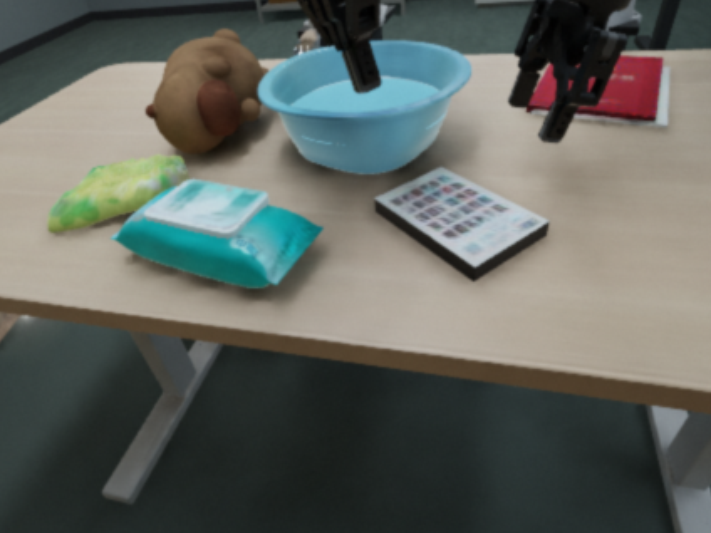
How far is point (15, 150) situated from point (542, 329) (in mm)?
801

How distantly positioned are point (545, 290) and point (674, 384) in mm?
113

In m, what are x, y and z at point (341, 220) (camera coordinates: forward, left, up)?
(0.516, 0.015, 0.049)

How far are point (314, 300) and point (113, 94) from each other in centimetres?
72.4

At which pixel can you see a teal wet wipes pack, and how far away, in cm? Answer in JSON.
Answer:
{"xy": [230, 225], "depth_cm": 42.3}

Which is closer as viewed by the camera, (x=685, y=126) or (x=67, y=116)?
(x=685, y=126)

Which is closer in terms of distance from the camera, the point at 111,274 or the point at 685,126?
the point at 111,274

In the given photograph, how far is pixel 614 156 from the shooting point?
22.22 inches

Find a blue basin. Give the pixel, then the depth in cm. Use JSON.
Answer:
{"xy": [349, 128], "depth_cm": 52.3}

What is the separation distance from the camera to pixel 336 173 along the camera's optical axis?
0.594m

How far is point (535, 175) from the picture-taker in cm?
54.9

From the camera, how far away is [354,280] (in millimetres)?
441

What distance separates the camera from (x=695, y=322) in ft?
1.216

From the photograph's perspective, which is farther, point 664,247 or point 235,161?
point 235,161

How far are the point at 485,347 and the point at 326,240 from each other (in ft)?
0.650

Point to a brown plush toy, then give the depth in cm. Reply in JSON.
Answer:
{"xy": [217, 76], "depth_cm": 63.4}

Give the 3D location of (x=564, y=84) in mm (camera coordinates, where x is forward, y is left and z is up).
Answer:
(437, -187, 163)

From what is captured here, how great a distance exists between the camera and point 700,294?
0.392 meters

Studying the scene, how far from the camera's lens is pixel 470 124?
66.2cm

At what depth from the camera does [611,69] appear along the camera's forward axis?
410 mm

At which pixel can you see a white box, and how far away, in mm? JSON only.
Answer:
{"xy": [443, 218], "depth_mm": 472}
